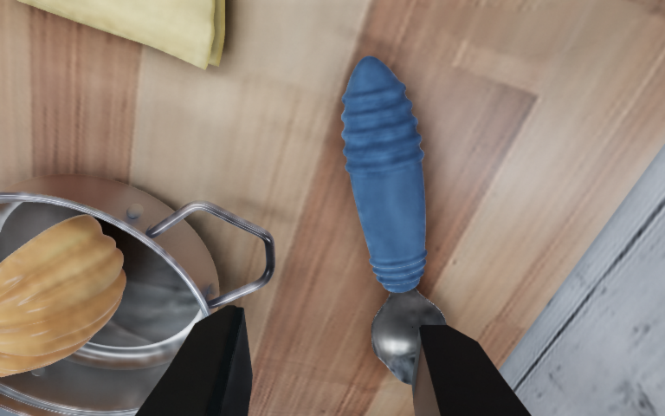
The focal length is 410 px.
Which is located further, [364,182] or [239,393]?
[364,182]

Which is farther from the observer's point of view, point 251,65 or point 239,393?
point 251,65

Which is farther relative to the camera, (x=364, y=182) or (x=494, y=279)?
(x=494, y=279)

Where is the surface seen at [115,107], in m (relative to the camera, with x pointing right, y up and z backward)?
(-0.067, 0.031, -0.127)

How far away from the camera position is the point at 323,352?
0.589 ft

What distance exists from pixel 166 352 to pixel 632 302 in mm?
174

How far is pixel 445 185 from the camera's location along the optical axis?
14.2cm

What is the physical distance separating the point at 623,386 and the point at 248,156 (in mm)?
139

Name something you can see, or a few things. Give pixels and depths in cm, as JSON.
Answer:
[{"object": "spoon", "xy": [376, 158], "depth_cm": 12.0}, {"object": "orange food", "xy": [56, 313], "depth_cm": 11.5}]

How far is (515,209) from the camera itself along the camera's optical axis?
0.484 feet

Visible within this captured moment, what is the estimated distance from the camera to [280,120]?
130 millimetres

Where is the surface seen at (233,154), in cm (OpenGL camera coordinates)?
(-3.3, 1.8, -13.5)

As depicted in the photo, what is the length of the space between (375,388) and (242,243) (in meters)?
0.097

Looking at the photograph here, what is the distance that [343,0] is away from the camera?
0.376ft

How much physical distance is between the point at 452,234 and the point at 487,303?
3.9cm

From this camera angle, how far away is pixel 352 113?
0.390ft

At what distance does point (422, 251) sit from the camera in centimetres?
13.8

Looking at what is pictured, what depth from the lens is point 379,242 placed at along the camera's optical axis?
13.3cm
